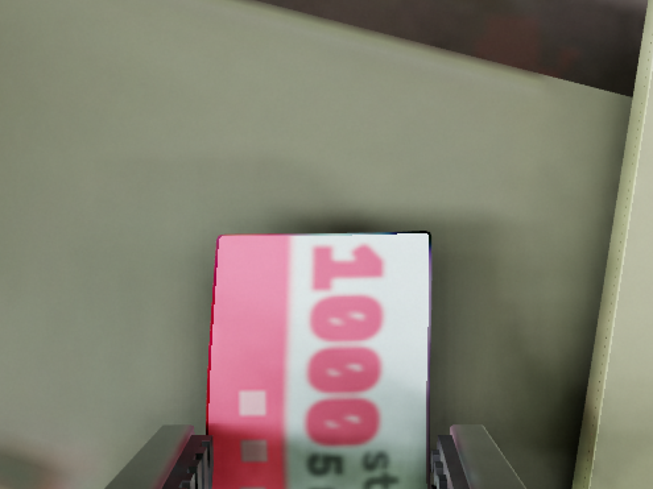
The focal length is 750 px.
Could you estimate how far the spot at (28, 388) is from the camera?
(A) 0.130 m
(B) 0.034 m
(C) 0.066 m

A

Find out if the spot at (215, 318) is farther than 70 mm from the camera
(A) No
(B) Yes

B

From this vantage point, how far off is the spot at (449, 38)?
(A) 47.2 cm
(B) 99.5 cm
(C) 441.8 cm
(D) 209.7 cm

B

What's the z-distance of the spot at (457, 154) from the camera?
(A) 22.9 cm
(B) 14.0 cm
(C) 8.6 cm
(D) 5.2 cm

B

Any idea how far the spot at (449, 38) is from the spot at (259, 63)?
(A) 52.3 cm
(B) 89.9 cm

B

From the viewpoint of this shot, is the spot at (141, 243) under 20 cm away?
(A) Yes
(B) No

A

